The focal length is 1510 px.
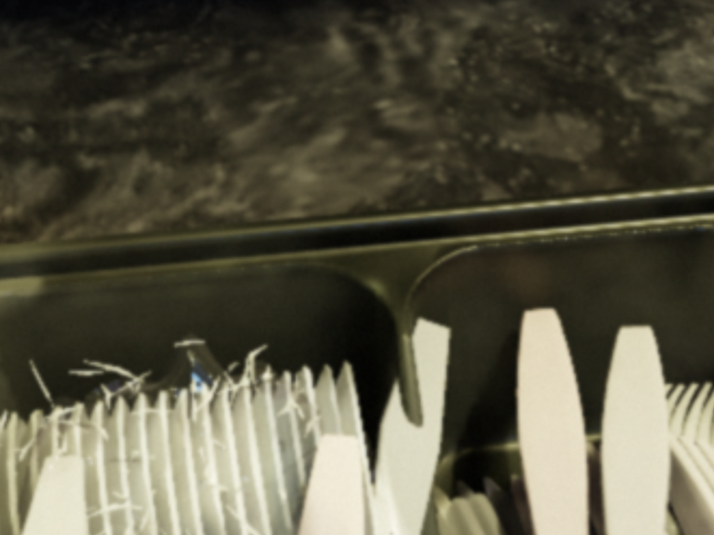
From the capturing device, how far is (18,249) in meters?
0.334

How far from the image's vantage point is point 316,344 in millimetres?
355

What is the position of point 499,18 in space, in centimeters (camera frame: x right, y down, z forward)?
(4.7, -8.3, 50.1)

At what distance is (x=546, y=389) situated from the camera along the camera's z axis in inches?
13.18

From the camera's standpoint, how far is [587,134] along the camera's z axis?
0.463 m

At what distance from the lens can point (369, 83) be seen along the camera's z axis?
48.0 cm

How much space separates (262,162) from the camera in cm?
45.6

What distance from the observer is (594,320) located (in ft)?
1.186

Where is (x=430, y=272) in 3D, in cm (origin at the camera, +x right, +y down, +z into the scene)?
(1.6, 0.1, 33.9)

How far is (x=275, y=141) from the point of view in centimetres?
46.2

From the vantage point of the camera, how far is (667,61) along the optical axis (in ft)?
1.593

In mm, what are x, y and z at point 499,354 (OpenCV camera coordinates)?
(34, 21, 365)
